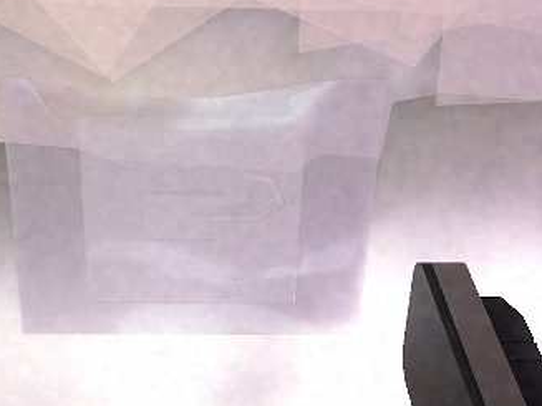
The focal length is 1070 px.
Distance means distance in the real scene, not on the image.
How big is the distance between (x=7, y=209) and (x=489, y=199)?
89 mm

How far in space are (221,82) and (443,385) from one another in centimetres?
6.5

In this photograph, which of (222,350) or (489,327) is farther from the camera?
(222,350)

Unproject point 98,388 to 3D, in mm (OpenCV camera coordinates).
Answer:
(-36, 38, 219)

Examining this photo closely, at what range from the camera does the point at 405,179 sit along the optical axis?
19.9cm

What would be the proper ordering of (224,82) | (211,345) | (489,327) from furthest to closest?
1. (211,345)
2. (224,82)
3. (489,327)

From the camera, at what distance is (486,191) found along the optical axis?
7.95 inches

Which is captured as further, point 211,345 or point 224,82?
point 211,345

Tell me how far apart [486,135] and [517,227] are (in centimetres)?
2.1

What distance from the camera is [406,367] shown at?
169 millimetres

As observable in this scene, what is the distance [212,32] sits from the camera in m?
0.17

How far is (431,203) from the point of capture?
0.664ft

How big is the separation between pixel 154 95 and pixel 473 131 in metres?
0.06

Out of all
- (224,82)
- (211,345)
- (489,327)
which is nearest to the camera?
(489,327)

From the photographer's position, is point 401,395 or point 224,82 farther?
point 401,395

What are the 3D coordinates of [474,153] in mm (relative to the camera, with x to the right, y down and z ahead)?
(37, -9, 198)

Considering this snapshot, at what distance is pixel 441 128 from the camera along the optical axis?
0.639 ft

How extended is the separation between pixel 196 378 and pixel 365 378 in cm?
3.5

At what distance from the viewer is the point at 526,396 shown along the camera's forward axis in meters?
0.14

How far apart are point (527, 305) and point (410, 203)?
35mm

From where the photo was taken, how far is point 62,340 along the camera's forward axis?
212 millimetres

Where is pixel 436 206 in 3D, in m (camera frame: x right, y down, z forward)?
(0.031, 0.001, 0.203)

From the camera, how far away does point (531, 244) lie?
0.684ft
